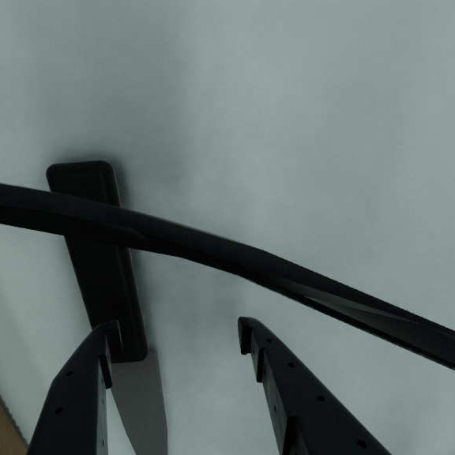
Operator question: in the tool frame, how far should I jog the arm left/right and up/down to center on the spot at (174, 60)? Left 1.0 centimeters and up 8.9 centimeters
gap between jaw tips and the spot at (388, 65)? Roughly 10.8 centimeters
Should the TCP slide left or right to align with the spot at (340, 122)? Right
